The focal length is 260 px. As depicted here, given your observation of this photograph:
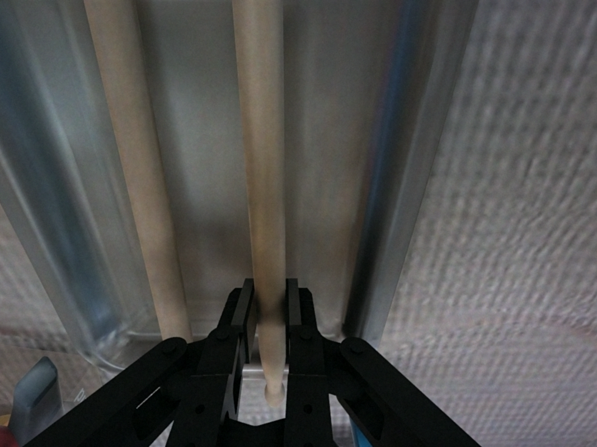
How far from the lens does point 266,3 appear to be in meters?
0.074

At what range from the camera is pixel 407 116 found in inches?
4.08

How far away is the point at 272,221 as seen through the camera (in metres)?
0.104

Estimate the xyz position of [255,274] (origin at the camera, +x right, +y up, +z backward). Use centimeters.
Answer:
(-2.0, -2.4, -11.9)

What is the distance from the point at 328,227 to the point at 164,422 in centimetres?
10.7

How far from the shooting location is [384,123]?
0.376 feet

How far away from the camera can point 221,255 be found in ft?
0.486

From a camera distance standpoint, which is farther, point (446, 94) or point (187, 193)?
point (187, 193)

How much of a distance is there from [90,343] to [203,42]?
17.8cm

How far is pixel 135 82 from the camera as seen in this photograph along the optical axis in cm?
9.2

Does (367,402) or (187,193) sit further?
(187,193)

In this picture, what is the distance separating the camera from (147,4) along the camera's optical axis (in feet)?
0.315

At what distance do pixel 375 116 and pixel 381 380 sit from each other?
4.09 inches

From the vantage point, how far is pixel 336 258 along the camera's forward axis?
0.498ft

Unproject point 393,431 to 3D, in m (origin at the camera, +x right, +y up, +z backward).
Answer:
(0.028, -0.061, -0.077)

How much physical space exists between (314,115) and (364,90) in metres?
0.024
